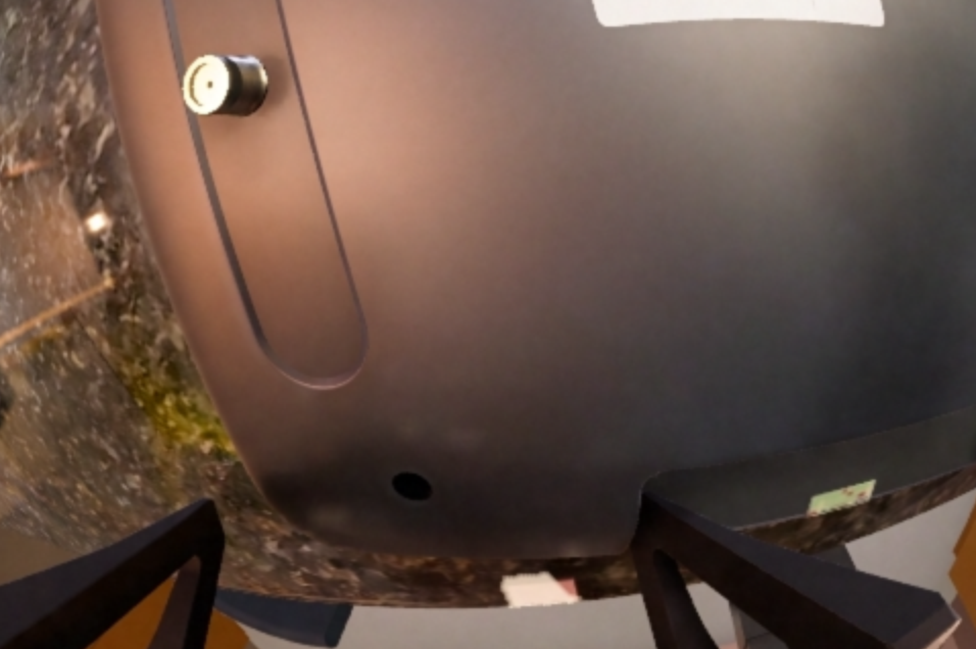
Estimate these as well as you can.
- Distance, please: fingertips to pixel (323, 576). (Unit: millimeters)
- Roughly 119 mm.
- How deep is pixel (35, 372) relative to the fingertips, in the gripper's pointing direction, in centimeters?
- About 9.5 cm.
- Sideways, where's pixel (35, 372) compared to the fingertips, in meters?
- 0.209 m left, more or less.
